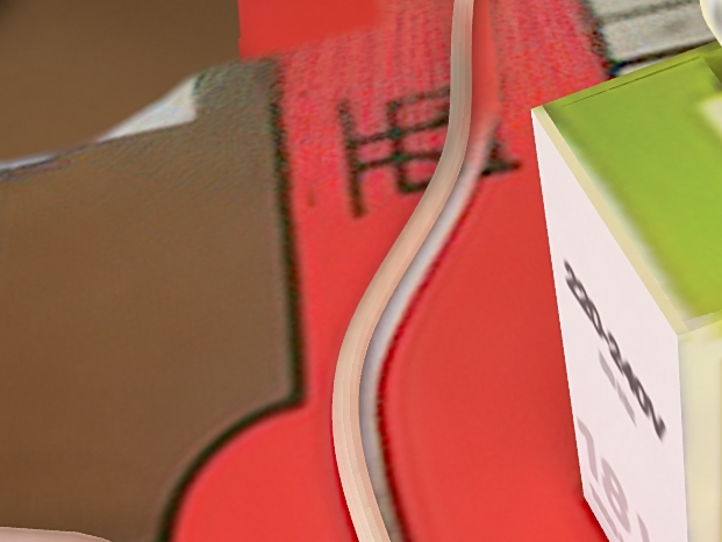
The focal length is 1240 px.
Question: The surface at (556, 116) is how far from the camera? Answer in a sentence.
Answer: In camera coordinates, the surface at (556, 116) has a depth of 20 cm.

Question: Which one is deeper in the image, the surface at (649, 442) or the surface at (370, 286)? Answer in a sentence.
Answer: Given the surface at (370, 286) and the surface at (649, 442), the farther one from the lens is the surface at (370, 286).

Question: Give me the difference in range between the surface at (585, 489) and the surface at (633, 334), the first being farther. Answer in a sentence.
Answer: In this image, the surface at (585, 489) is behind the surface at (633, 334) by roughly 9 cm.

Question: What distance separates the surface at (633, 334) from the surface at (649, 442)? Answer in a sentence.
Answer: The segment joining the surface at (633, 334) and the surface at (649, 442) has a length of 3 cm.

